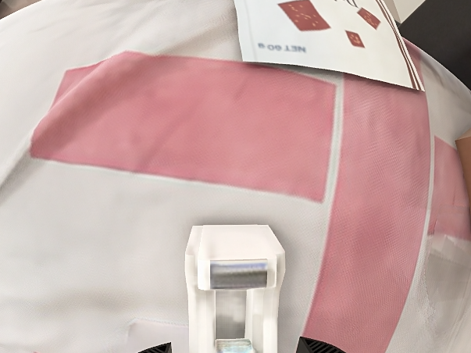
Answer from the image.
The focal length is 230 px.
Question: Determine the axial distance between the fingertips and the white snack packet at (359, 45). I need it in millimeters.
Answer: ~30 mm

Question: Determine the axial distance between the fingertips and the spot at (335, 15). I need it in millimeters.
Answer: ~33 mm

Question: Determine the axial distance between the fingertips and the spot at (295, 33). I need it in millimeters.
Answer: ~29 mm

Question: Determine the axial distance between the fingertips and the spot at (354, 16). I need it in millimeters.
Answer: ~33 mm

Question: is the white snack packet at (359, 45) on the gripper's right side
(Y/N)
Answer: Y

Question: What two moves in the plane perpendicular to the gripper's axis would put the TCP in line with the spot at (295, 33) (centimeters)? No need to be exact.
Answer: 5 cm right; 20 cm up

